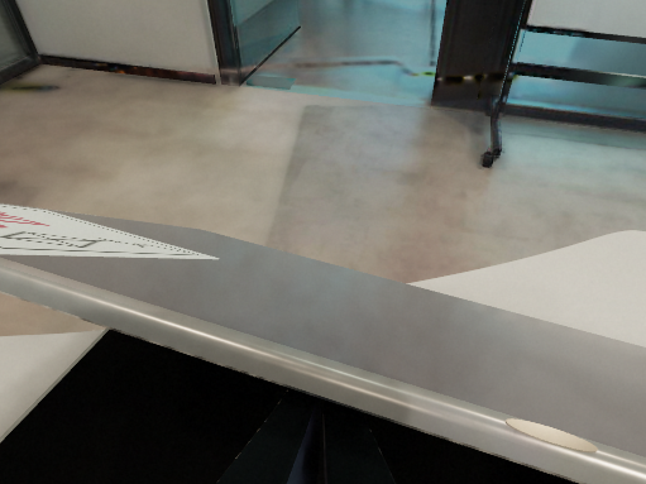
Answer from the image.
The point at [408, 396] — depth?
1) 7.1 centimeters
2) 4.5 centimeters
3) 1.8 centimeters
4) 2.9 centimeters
1

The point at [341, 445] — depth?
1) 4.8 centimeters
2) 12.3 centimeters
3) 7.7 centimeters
3

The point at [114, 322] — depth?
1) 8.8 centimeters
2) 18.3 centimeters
1

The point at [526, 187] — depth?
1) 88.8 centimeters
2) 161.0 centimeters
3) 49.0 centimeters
2

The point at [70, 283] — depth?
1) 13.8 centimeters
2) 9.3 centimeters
2

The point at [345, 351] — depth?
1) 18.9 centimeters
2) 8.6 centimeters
2

